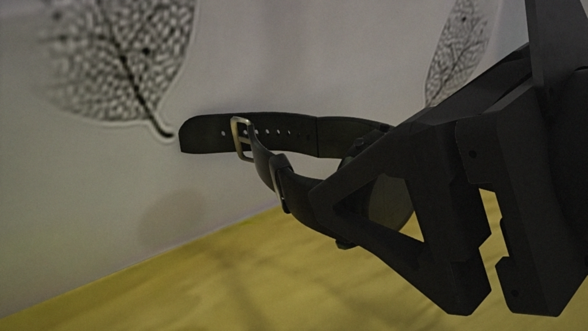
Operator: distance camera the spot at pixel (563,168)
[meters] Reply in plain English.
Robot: Close to 0.189 m.
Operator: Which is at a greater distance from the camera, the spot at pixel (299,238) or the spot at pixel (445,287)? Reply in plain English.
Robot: Looks like the spot at pixel (299,238).
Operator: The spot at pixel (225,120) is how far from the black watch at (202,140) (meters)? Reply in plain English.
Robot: Roughly 0.017 m in a straight line.
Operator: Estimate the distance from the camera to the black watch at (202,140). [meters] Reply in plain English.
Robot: Somewhere near 0.330 m.
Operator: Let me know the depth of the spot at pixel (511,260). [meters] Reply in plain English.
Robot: 0.189 m, roughly.
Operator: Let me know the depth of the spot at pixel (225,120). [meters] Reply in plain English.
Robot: Roughly 0.325 m from the viewpoint.
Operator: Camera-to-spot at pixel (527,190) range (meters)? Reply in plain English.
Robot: About 0.182 m from the camera.
